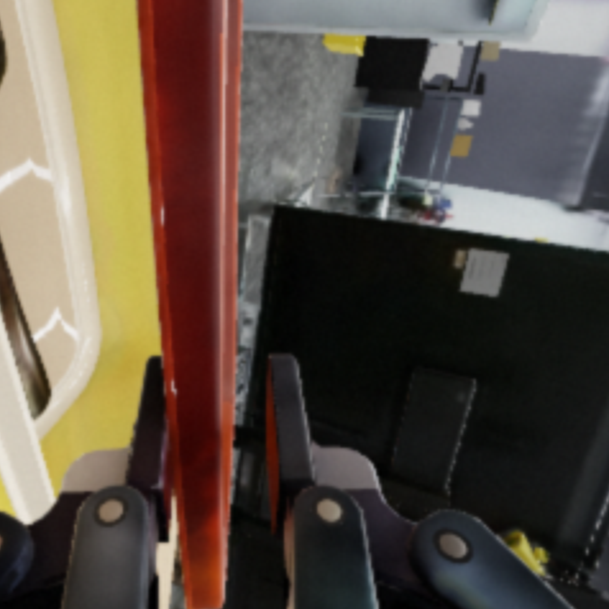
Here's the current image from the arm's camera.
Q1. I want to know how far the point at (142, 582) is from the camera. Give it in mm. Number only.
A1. 69

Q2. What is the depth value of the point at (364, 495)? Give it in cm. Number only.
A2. 9.3

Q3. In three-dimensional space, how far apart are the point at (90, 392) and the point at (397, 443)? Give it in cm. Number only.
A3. 111.3

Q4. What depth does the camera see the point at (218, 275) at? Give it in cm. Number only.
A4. 8.1

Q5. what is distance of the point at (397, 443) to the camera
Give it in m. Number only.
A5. 1.260

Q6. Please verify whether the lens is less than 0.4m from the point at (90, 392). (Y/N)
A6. Y

